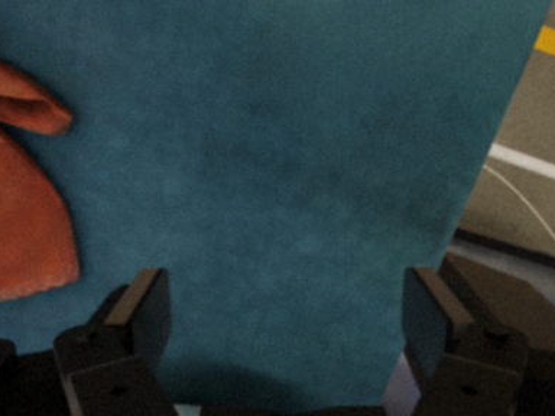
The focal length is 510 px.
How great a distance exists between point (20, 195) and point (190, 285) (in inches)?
4.79

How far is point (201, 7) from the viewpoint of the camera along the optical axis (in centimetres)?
29.9

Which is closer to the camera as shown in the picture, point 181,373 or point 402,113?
point 402,113

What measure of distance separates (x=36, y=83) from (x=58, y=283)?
13.1 cm

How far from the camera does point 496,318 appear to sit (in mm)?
506

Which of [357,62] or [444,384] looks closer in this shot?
[444,384]

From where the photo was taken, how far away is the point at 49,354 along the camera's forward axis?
10.8cm

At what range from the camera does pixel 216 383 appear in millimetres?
369

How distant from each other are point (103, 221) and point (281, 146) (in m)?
0.129

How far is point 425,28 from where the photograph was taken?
0.987 ft

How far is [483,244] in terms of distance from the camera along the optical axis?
0.923 metres

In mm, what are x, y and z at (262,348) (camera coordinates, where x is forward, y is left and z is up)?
(361, 11, -101)

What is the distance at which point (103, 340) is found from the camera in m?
0.104

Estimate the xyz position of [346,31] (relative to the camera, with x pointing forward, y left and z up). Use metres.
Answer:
(0.302, -0.041, 0.106)

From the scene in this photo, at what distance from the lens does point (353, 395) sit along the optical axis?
1.214 feet

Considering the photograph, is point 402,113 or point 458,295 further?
point 402,113

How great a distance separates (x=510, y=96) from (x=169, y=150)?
0.706 feet

